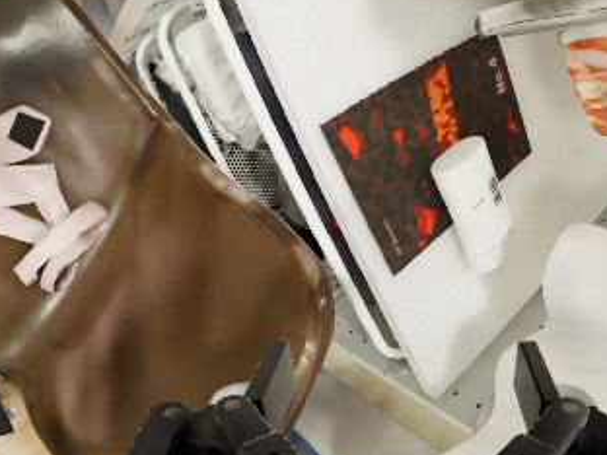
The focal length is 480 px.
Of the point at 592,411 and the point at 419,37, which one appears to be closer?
the point at 592,411

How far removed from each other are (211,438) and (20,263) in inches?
23.83

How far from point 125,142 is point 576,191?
2.013ft

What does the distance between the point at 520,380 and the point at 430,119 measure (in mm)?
267

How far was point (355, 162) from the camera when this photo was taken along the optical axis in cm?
34.6

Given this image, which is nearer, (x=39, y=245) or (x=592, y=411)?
(x=592, y=411)

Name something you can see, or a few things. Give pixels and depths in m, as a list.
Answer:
- white cylindrical container (487, 232): 0.385 m
- brown chair (72, 350): 0.600 m
- magazine (477, 88): 0.392 m

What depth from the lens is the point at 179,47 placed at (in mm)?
547

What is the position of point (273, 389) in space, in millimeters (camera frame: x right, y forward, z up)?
(-12, 154, -54)

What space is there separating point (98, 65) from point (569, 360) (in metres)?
0.653

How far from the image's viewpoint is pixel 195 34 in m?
0.548

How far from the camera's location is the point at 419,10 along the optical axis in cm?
35.3

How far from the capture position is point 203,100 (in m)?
0.589

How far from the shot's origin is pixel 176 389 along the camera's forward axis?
0.482 meters

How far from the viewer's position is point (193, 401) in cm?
46.7

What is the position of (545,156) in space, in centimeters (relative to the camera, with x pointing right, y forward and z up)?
(26.2, 46.6, 7.9)

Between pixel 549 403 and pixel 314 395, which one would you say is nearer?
pixel 549 403

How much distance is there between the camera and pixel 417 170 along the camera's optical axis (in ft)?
1.232
